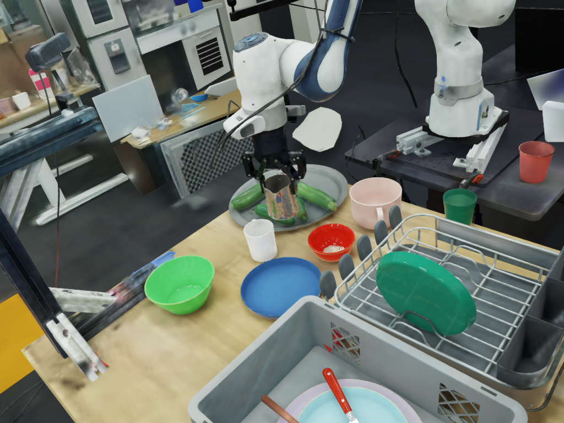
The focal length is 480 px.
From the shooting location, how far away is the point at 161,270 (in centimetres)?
110.0

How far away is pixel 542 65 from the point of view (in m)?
1.700

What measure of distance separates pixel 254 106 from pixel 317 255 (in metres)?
0.372

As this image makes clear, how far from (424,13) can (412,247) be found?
0.601m

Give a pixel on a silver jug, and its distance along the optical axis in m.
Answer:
(287, 201), 1.079 m

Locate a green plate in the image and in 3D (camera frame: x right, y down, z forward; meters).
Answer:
[426, 281], at (0.231, 0.112, 0.762)

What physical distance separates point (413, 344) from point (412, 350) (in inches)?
0.55

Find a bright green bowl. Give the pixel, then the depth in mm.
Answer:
(196, 273), 1114 mm

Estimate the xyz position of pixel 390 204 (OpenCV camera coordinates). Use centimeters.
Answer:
(25.8, -1.8, 112.7)

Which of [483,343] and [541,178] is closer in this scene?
[483,343]

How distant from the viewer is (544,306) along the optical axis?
802mm

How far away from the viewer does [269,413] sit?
0.816 meters

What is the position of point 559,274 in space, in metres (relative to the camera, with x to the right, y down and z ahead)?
(0.492, 0.111, 0.842)

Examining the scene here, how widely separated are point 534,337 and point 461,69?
0.722 meters

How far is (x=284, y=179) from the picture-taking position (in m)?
1.118

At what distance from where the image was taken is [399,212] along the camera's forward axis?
1.031 m

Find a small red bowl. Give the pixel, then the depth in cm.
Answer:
(319, 237), 115.3 cm

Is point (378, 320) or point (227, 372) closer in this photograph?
point (227, 372)

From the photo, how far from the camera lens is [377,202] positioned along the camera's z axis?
1259mm

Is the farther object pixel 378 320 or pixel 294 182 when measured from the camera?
pixel 294 182

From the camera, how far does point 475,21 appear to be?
1.097 metres
